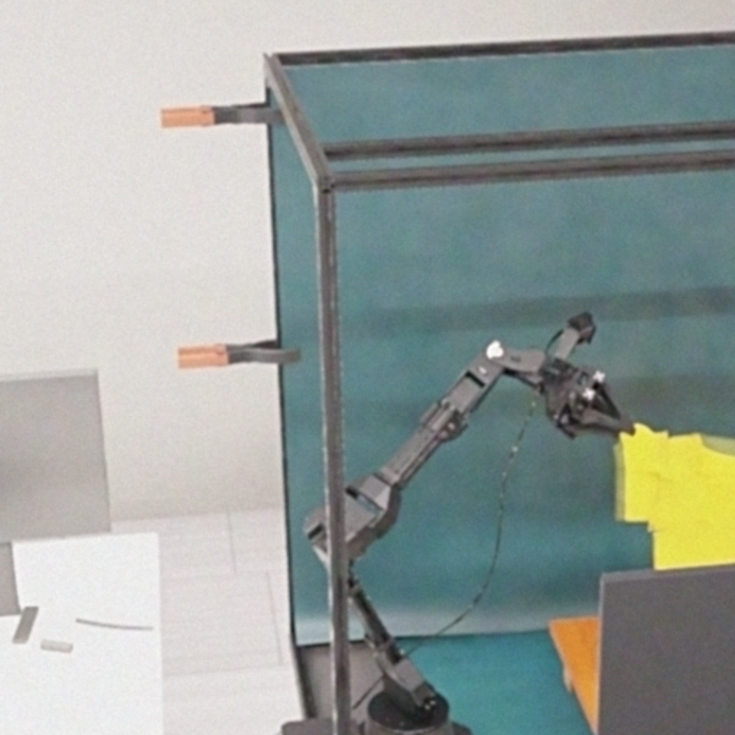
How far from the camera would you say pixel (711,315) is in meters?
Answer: 2.59 m
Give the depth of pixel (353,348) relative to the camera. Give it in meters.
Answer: 2.53 m
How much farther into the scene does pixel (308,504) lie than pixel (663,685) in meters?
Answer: 1.11 m
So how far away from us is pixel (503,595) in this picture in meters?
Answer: 2.72 m
